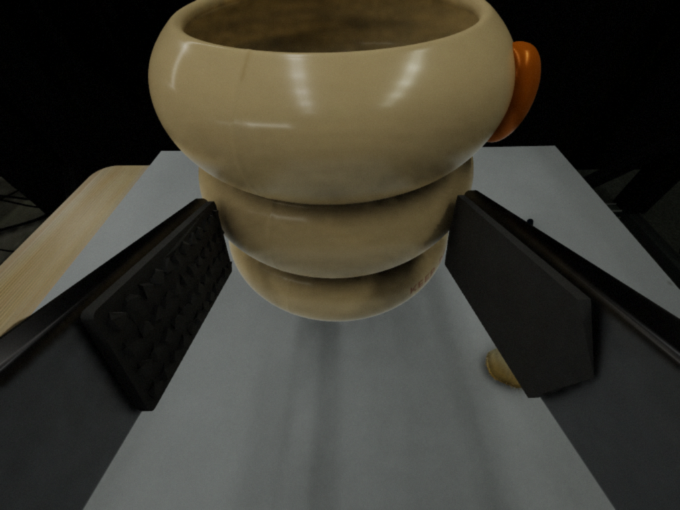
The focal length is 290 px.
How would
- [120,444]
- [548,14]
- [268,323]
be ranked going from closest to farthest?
1. [120,444]
2. [268,323]
3. [548,14]

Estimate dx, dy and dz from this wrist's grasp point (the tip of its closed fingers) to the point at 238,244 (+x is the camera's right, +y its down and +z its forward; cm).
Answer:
(-3.2, 0.3, 0.1)

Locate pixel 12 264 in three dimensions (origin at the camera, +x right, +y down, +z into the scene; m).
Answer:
(-0.328, 0.010, 0.286)

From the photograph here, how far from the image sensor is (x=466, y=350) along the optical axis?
0.19 m

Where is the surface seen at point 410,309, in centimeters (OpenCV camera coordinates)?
(5.3, 4.1, 21.5)

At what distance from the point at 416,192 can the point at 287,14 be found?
3.82 inches

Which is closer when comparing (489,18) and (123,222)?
(489,18)

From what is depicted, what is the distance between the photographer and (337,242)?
7.8 centimetres

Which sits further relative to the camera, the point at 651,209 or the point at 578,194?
the point at 651,209

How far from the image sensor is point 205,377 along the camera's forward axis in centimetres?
18.8

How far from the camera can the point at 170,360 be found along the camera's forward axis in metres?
0.06

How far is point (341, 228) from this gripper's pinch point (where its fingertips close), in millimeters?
14

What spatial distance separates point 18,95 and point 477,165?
3.972 ft

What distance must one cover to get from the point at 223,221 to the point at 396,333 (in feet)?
0.50

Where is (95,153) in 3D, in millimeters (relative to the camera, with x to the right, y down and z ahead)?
(-847, -351, 988)

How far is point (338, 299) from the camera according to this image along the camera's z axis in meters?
0.10

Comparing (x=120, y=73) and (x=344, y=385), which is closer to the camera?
(x=344, y=385)

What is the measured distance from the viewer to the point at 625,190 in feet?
3.64

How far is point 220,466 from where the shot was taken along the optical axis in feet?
0.52

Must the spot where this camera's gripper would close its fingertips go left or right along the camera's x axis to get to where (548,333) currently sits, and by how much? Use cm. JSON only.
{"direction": "right", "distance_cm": 3.6}

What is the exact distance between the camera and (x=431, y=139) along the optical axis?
0.189ft

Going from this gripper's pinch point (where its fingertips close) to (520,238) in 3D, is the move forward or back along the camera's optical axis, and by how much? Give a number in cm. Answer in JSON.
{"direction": "back", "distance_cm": 3.1}

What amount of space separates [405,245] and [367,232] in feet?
0.04

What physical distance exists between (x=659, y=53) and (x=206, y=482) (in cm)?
169.9

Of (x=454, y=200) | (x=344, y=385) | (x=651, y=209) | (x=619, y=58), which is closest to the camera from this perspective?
(x=454, y=200)

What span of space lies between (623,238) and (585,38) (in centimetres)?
120.6

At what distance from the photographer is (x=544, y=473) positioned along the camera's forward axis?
151mm
